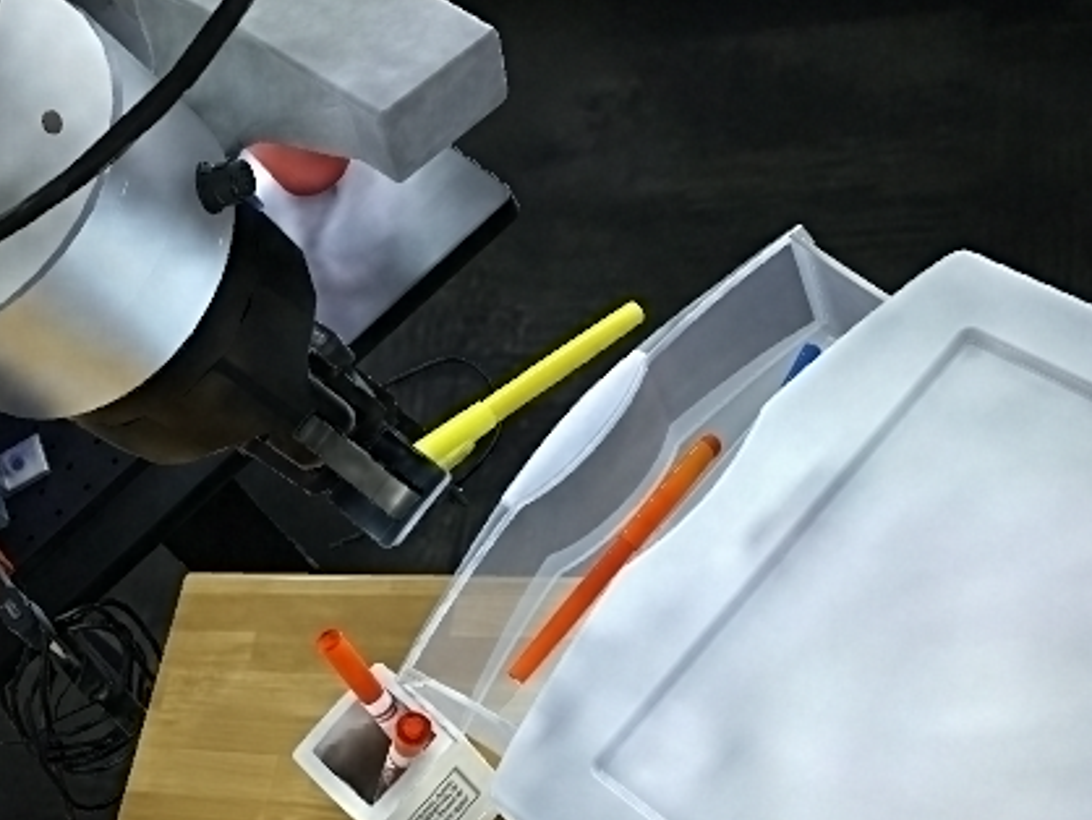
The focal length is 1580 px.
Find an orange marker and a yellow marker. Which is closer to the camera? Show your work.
Orange marker: at (620, 554), depth ~ 66.0 cm
Yellow marker: at (552, 364), depth ~ 56.9 cm
Compare the depths: 56.9 < 66.0
Answer: yellow marker
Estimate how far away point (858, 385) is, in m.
0.57
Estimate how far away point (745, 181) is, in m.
2.01
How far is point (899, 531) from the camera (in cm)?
54.5
